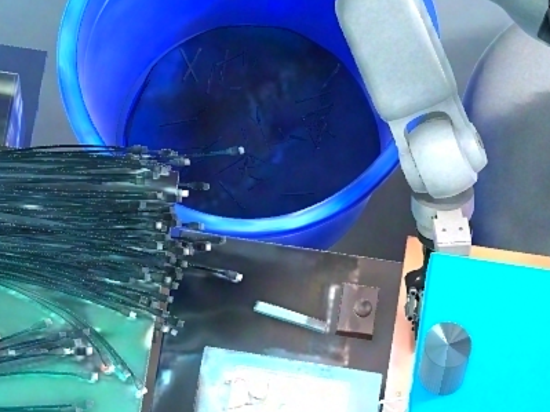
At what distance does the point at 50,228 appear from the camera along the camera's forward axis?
4451 mm

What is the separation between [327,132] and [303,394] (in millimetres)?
819

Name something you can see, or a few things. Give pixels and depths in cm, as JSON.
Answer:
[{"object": "pale thin bar", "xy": [298, 318], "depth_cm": 447.3}]

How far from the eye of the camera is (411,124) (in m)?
4.739

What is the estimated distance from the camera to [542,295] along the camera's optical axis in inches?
139.77

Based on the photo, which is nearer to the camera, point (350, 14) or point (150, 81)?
point (350, 14)

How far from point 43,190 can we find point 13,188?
0.129ft

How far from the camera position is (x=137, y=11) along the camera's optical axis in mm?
5019

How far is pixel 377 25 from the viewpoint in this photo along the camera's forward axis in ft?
13.362

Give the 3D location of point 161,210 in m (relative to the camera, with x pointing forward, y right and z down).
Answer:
(4.487, -0.147, 0.005)

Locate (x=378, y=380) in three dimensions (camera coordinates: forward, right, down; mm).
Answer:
(4413, 132, 223)

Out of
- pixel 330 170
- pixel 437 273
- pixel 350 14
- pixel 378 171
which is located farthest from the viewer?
pixel 330 170

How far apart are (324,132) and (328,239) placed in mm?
171

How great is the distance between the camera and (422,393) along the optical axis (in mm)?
3515

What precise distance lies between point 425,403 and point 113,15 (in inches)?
61.06

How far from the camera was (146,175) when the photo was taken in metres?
4.496

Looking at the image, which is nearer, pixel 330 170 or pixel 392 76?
pixel 392 76

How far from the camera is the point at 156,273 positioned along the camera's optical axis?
445.7 centimetres
